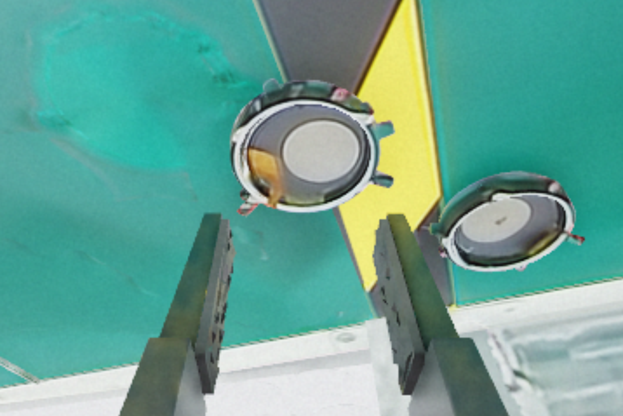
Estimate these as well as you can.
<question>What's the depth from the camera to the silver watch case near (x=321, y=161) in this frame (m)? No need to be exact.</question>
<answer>It's roughly 0.14 m from the lens.</answer>
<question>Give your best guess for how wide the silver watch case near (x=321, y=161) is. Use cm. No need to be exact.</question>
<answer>About 5 cm across.</answer>
